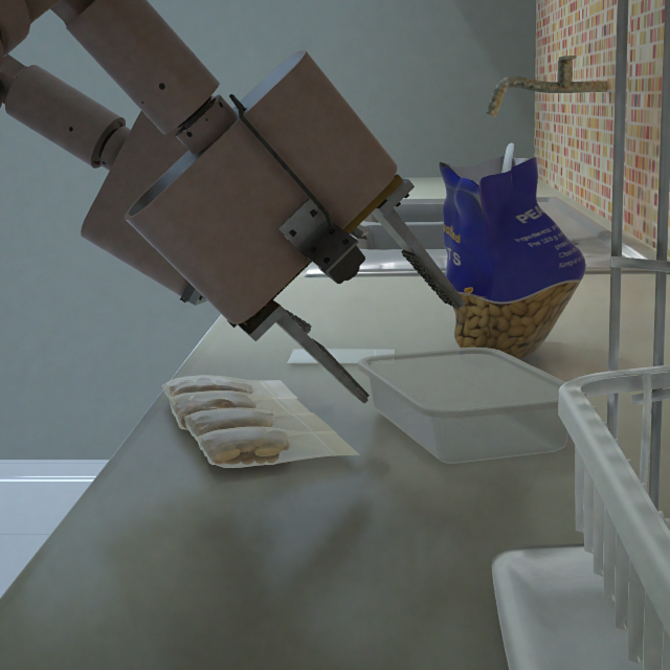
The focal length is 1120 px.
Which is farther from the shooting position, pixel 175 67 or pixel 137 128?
pixel 137 128

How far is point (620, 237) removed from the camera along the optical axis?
0.50 meters

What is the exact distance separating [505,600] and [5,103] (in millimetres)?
607

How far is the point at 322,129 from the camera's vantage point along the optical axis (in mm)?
687

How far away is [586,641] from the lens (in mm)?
464

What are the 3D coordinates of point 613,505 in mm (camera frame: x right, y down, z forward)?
(91, 55, 365)

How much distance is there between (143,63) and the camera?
0.65 metres

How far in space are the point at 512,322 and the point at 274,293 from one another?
35.1 cm

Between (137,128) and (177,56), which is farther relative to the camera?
(137,128)

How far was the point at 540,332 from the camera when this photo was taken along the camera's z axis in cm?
101.0

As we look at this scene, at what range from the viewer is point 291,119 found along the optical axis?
26.74 inches

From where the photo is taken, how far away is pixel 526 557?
528 millimetres

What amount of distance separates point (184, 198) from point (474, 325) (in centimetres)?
41.1

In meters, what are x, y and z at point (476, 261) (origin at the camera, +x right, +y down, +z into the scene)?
(0.126, -0.065, 0.995)

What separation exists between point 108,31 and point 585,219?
5.294ft

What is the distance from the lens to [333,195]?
0.70m

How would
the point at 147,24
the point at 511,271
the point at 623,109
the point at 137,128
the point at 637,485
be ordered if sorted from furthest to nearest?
the point at 511,271 > the point at 137,128 > the point at 147,24 > the point at 623,109 > the point at 637,485
